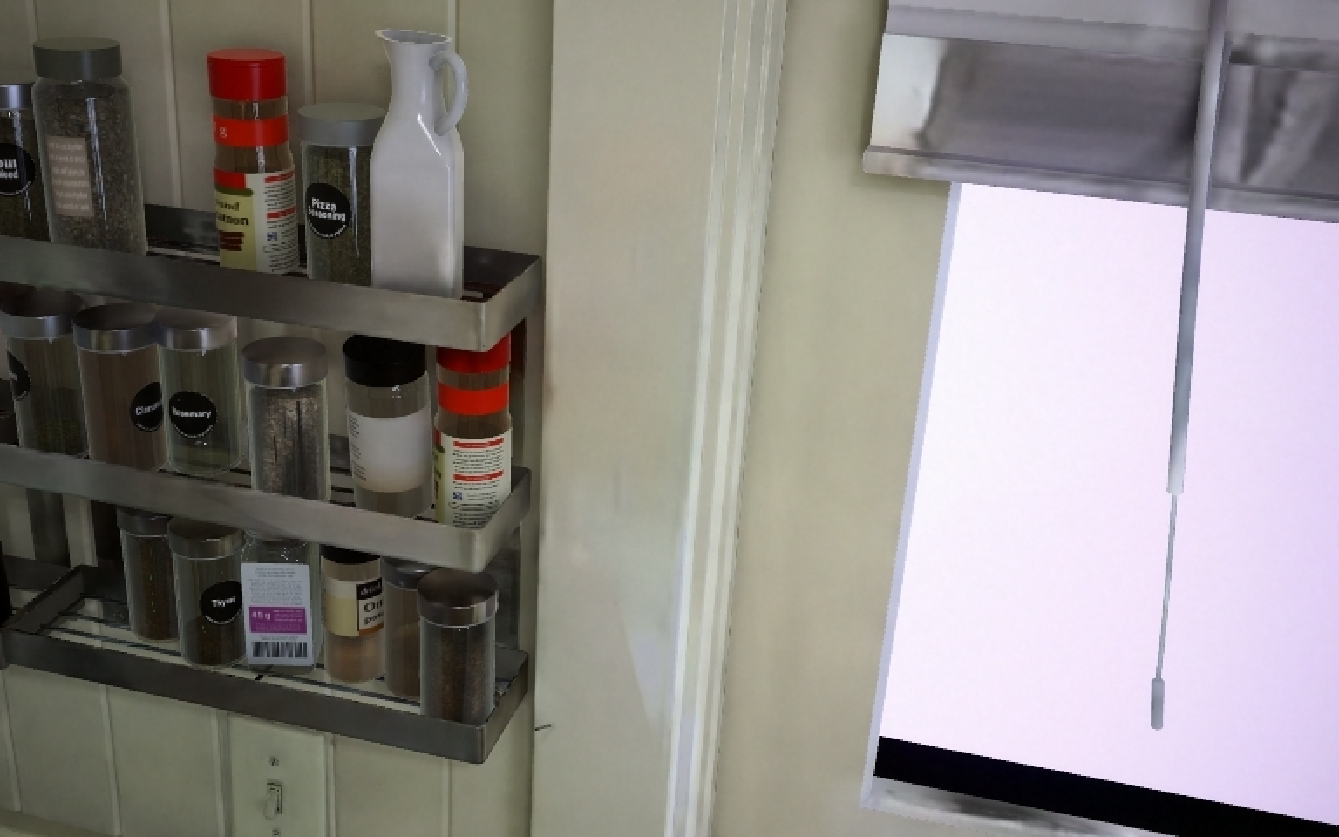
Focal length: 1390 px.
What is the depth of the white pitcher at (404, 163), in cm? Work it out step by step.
Actual size ~ 4.7 cm
Edges: (369, 162), (463, 165)
Apparent size = sqrt((463 - 369)**2 + (165 - 162)**2) = 94 px
Distance from the camera = focal length * actual size / apparent size = 1390 * 4.7 / 94 = 69.5 cm
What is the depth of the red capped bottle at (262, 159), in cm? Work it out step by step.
Actual size ~ 4.0 cm
Edges: (213, 163), (292, 158)
Apparent size = sqrt((292 - 213)**2 + (163 - 158)**2) = 79 px
Distance from the camera = focal length * actual size / apparent size = 1390 * 4.0 / 79 = 70.4 cm
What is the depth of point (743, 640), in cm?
94.5
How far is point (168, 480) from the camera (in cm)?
76.6
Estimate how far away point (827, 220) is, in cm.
82.3
